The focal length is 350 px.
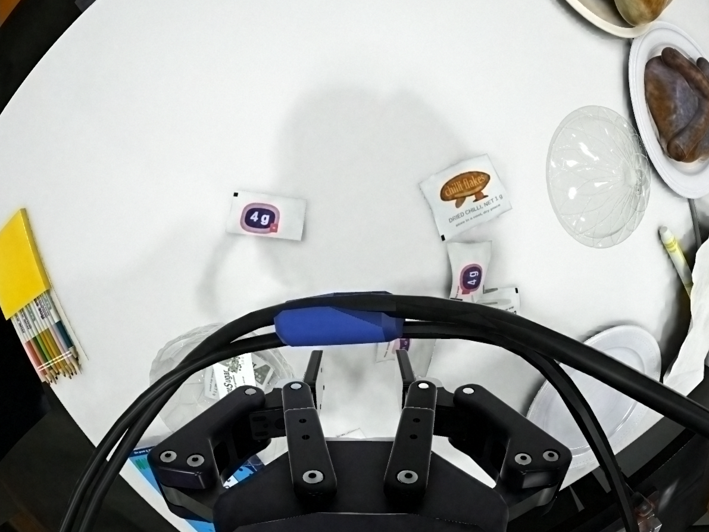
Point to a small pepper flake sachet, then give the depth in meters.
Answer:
(471, 196), 0.250 meters

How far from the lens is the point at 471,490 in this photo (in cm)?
8.2

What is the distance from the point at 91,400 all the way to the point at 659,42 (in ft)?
2.40

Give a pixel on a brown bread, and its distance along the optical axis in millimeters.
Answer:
(670, 86), 197 millimeters

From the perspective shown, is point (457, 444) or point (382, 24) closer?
point (457, 444)

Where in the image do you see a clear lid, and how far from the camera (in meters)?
(605, 164), 0.213 meters

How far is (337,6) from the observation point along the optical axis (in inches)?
8.64

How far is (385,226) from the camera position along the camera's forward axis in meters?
0.26

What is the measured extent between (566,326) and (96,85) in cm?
48.9

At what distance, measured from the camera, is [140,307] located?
277 millimetres

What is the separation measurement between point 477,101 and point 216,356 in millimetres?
248

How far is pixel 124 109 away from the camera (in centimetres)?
23.8

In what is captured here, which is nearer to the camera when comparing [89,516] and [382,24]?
[89,516]

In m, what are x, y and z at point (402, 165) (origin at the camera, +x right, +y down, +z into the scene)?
(0.035, -0.074, 0.248)

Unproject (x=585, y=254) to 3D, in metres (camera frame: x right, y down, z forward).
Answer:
(0.203, -0.010, 0.261)

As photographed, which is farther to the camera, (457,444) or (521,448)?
(457,444)

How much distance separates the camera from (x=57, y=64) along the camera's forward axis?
223 mm

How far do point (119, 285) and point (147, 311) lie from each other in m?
0.04

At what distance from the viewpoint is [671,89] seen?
19.7 centimetres

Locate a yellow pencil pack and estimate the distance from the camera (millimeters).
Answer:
(5, 267), 262 millimeters

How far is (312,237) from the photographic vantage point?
26.1 cm
